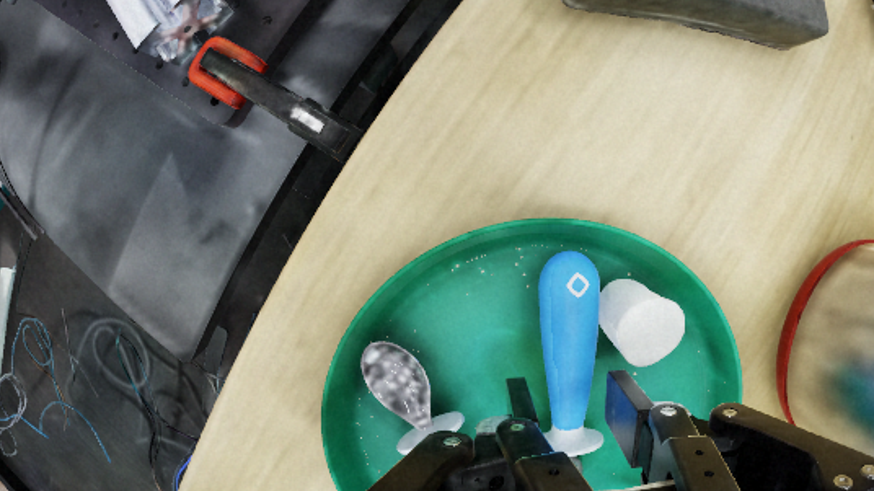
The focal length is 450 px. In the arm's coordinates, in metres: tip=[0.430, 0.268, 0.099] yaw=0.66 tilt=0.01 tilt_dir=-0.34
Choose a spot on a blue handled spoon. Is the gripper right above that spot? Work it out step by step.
Blue handled spoon: pixel (385, 377)
Spot straight below the gripper: (563, 392)
Error right in the picture ≈ -0.072 m
Error up in the picture ≈ 0.004 m
Picture right, in the arm's axes = (cos(yaw), sin(yaw)) = (cos(0.66), sin(0.66)) = (0.790, 0.613)
Picture up, in the arm's axes = (-sin(yaw), cos(yaw)) = (-0.613, 0.790)
Move = error right × picture right + error up × picture up = -0.072 × (0.790, 0.613) + 0.004 × (-0.613, 0.790) = (-0.059, -0.041) m
Target = tip + move = (0.430, 0.268) + (-0.059, -0.041) = (0.371, 0.227) m
Distance to move = √((-0.059)² + (-0.041)²) = 0.072 m
Lined up (within 0.02 m)? 0.072 ≥ 0.02, so no
